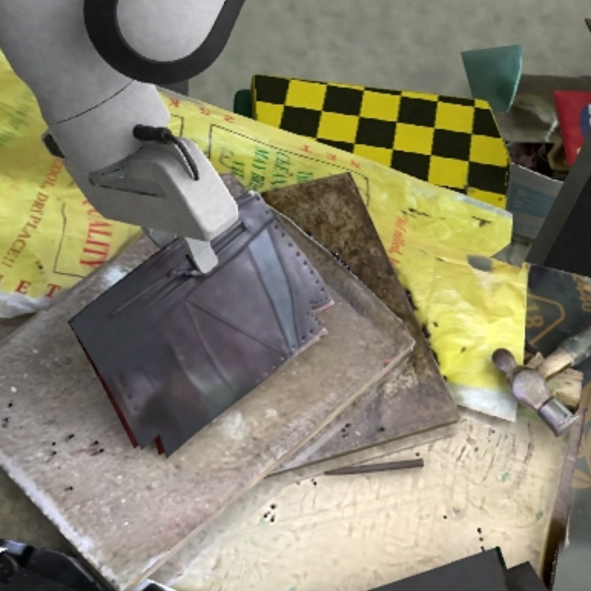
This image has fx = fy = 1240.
Q: How much distance separates the camera from the flat rectangular slab at (379, 413)?
A: From the viewpoint of this photo, the flat rectangular slab at (379, 413) is 113.3 cm away.
Q: Figure out whether the surface at (203, 112) or the surface at (91, 527) is nearer the camera.
A: Between the surface at (91, 527) and the surface at (203, 112), the lens is nearest to the surface at (91, 527).
Q: Give me the depth of the surface at (429, 375).
A: From where the picture was taken, the surface at (429, 375) is about 115.6 cm away.
Q: What is the true 3D distance from the surface at (224, 375) to the flat rectangular slab at (379, 413)?
A: distance from the surface at (224, 375) to the flat rectangular slab at (379, 413) is roughly 15.4 cm
